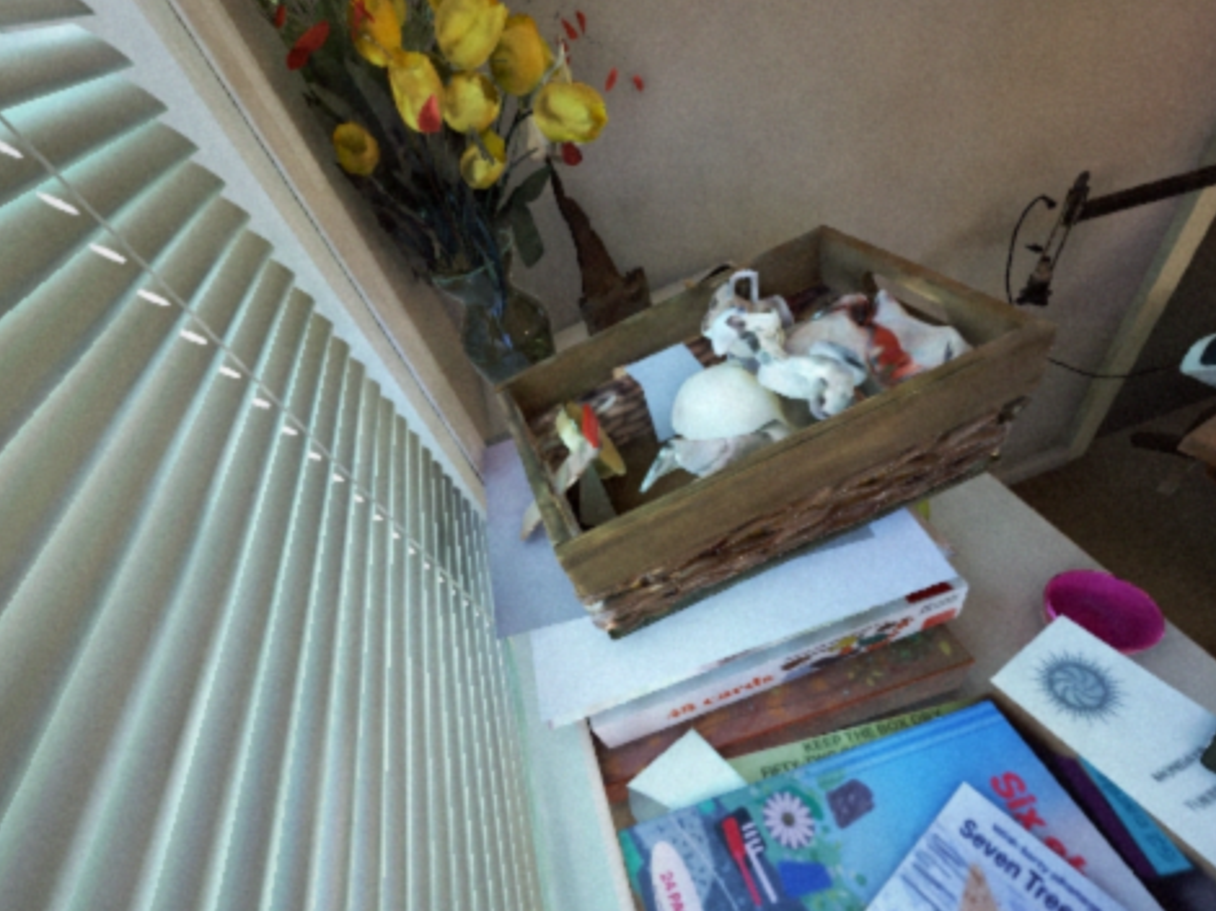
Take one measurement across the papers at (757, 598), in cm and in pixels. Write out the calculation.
Physical span ≈ 28.3 cm
Opposite edges: (535, 676), (931, 538)
Span in the image = sqrt((931 - 535)^2 + (676 - 538)^2) = 419 px
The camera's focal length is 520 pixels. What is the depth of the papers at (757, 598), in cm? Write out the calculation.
Distance from the camera = focal length * physical span / span in the image = 520 * 28.3 / 419 = 35.1 cm
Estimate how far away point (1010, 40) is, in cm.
72.1
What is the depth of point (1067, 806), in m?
0.29
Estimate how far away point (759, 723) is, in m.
0.36
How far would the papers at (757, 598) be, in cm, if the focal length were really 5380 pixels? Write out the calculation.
Distance from the camera = focal length * physical span / span in the image = 5380 * 28.3 / 419 = 363.4 cm
